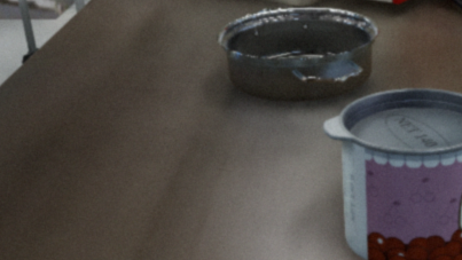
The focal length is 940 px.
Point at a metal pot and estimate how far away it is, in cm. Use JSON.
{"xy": [276, 48], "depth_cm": 62.6}
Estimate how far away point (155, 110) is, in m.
0.553
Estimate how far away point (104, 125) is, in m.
0.535
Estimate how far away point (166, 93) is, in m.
0.577
